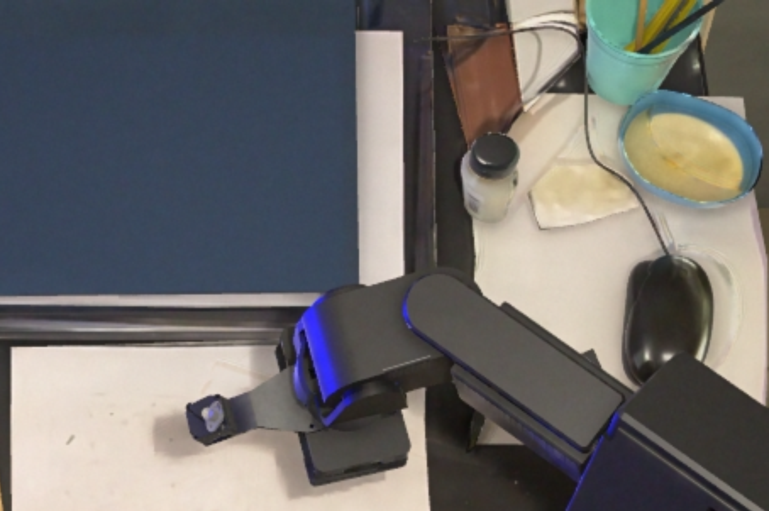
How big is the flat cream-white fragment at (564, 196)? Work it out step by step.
Physical size ≈ 7.0 cm
Opposite edges: (532, 206), (621, 179)
Apparent size = √((621 - 532)² + (206 - 179)²) = 93 px
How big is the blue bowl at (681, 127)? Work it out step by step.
Physical size ≈ 10.8 cm
Opposite edges: (621, 128), (760, 175)
Apparent size = √((760 - 621)² + (175 - 128)²) = 147 px
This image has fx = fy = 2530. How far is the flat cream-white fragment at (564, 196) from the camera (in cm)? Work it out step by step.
Distance from the camera = focal length · physical size / apparent size = 2530 · 7.0 / 93 = 190.4 cm
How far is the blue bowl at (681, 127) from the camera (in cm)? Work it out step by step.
Distance from the camera = focal length · physical size / apparent size = 2530 · 10.8 / 147 = 185.9 cm
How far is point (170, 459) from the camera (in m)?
1.823
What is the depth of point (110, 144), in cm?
183.1
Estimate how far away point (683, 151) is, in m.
1.881
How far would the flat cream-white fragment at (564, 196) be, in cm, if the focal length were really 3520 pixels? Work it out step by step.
Distance from the camera = focal length · physical size / apparent size = 3520 · 7.0 / 93 = 264.9 cm
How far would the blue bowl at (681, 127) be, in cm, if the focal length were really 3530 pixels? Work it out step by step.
Distance from the camera = focal length · physical size / apparent size = 3530 · 10.8 / 147 = 259.3 cm
